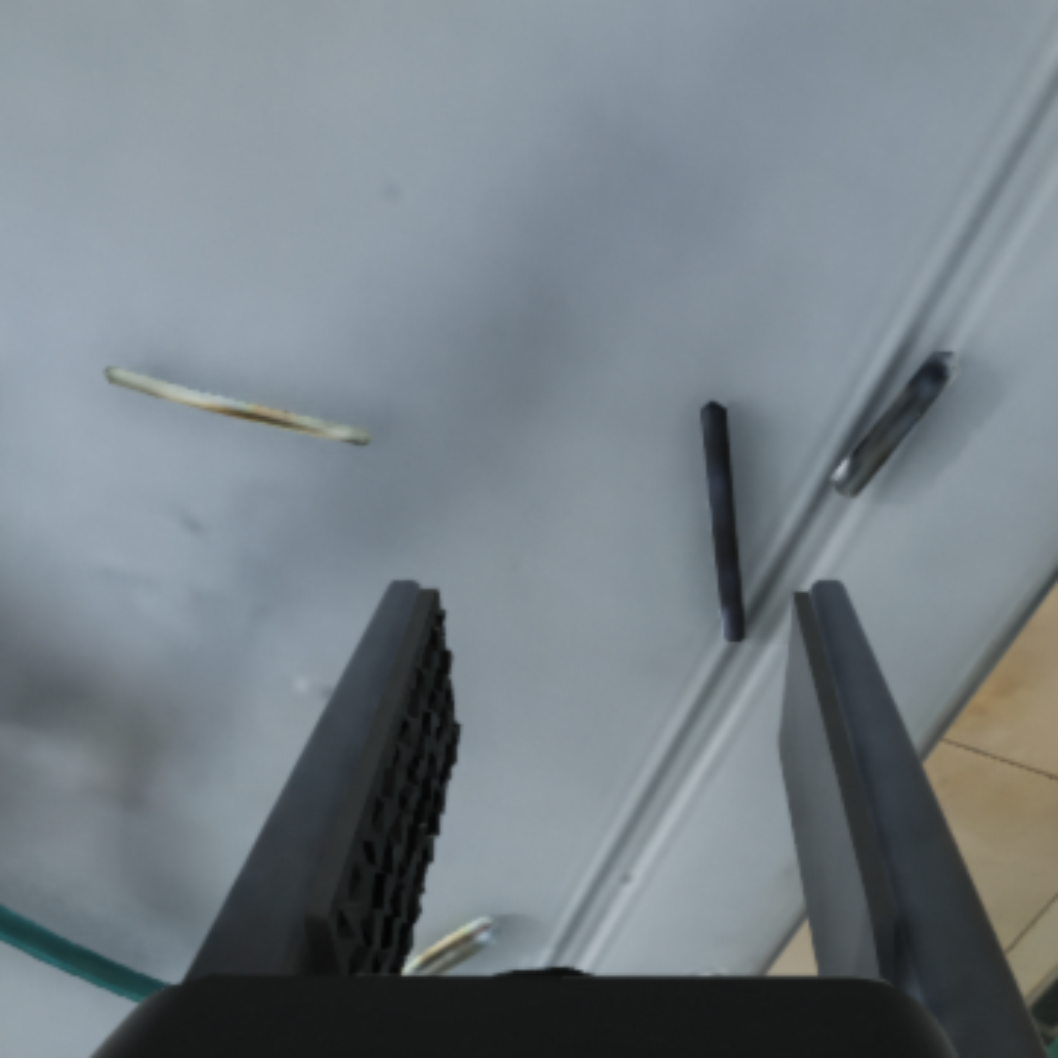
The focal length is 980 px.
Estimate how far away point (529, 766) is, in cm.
20.3
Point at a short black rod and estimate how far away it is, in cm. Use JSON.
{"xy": [725, 508], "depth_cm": 17.0}
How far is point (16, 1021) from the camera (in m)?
0.240
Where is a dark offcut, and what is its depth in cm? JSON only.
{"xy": [909, 402], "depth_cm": 16.1}
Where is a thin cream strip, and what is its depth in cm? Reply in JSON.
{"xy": [191, 400], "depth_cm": 15.8}
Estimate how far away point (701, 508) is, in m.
0.174
